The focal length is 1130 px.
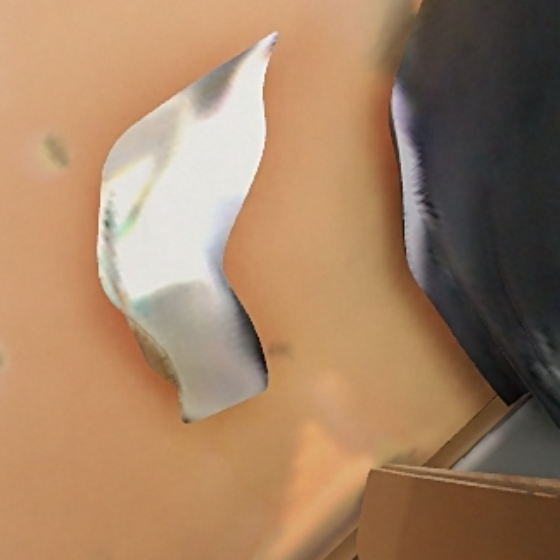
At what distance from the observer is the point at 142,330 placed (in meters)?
0.20

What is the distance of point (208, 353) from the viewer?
0.20m

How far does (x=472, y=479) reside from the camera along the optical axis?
0.289 feet

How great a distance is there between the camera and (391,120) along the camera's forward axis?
0.22 meters

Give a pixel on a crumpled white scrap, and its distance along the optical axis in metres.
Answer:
[189,201], 0.200 metres

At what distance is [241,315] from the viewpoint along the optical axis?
0.20 m

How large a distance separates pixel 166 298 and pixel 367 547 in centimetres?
8.8

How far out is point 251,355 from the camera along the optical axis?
204 millimetres

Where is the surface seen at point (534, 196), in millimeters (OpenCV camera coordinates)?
(42, -14, 198)

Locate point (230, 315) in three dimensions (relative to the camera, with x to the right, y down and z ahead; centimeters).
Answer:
(-0.9, 0.6, 20.4)

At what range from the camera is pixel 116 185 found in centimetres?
20.1

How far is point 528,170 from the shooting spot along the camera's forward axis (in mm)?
199
